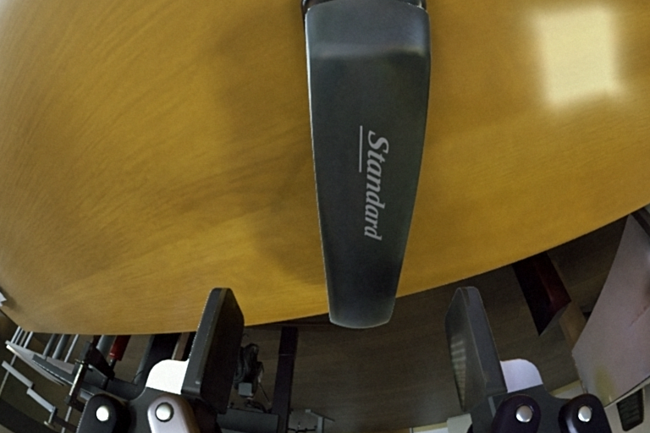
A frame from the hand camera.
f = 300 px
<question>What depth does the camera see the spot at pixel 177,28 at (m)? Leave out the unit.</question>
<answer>0.098</answer>
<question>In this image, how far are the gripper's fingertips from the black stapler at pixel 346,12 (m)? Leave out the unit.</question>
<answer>0.085</answer>
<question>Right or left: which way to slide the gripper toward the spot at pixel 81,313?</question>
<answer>left</answer>
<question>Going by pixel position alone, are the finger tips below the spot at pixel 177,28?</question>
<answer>yes</answer>
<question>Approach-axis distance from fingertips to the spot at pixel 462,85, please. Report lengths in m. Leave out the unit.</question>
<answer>0.057</answer>
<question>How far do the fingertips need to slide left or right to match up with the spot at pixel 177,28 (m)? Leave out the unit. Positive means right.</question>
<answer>-0.070</answer>
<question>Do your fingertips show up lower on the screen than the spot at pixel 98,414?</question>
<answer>no</answer>
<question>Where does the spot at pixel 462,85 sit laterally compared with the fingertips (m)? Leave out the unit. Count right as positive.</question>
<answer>0.050</answer>
